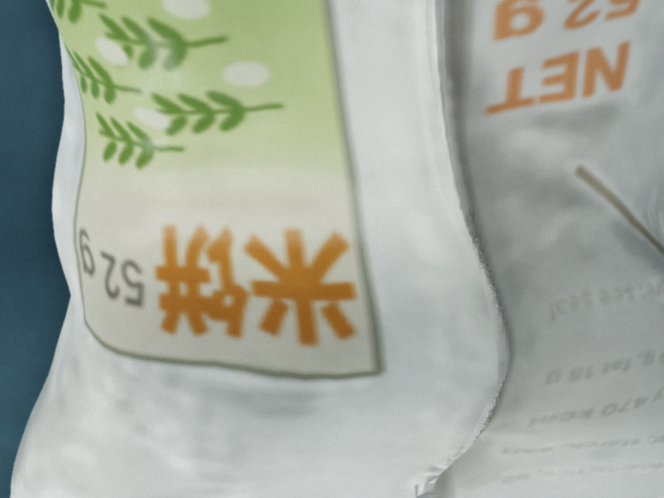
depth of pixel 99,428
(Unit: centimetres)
16.5 cm
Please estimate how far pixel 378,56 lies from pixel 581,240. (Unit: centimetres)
4.2 cm
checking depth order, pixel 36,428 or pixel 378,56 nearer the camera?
pixel 378,56
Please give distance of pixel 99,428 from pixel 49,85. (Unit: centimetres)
4.7 cm
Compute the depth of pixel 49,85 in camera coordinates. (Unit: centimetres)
17.0 cm
